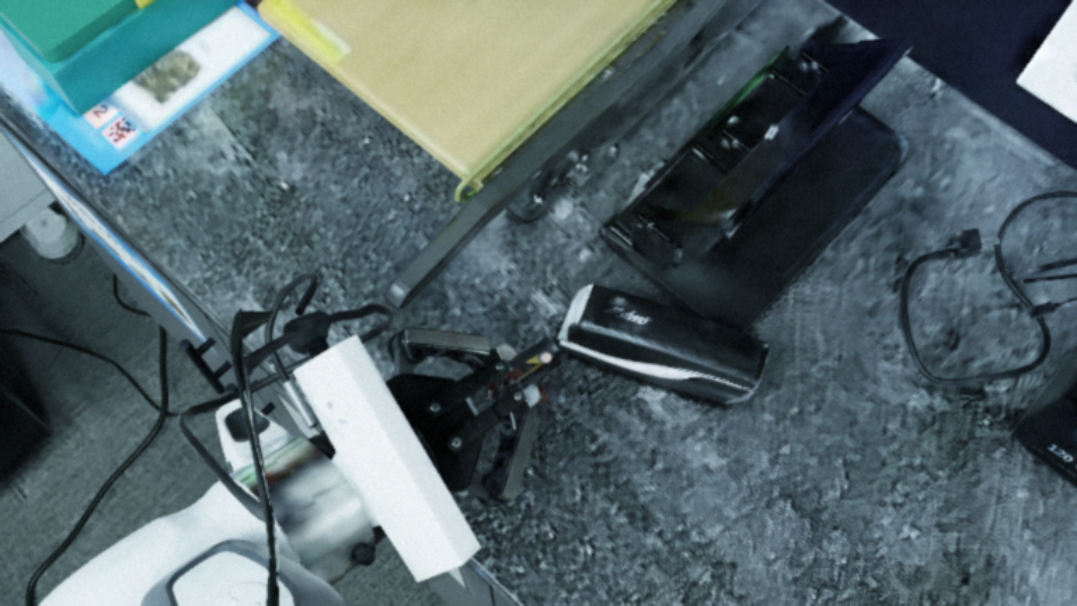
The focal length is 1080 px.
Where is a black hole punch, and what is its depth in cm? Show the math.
Position in the image: (802, 178)
Edges: (660, 289), (889, 39)
Size in pixels = sqrt((889 - 660)**2 + (289 - 39)**2) = 339 px
True size ~ 27.5 cm
Depth = focal length * true size / size in pixels = 1080 * 27.5 / 339 = 87.6 cm
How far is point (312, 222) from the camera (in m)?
0.949
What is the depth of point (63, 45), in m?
0.924
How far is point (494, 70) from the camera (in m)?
0.954
